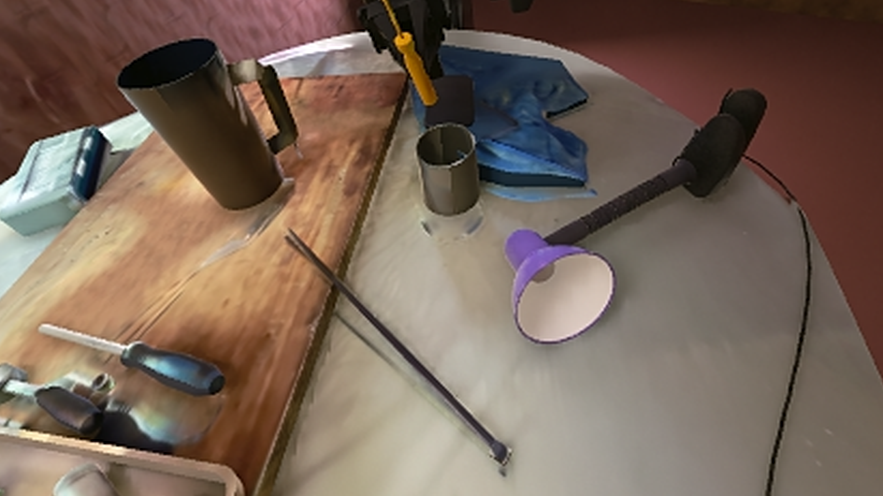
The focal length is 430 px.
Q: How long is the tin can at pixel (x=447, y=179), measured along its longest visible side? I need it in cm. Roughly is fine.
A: 12 cm
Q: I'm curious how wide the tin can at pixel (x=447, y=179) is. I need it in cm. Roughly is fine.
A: 7 cm
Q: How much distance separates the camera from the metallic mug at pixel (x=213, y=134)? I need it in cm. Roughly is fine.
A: 50 cm
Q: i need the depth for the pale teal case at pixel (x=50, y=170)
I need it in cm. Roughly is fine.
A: 68 cm
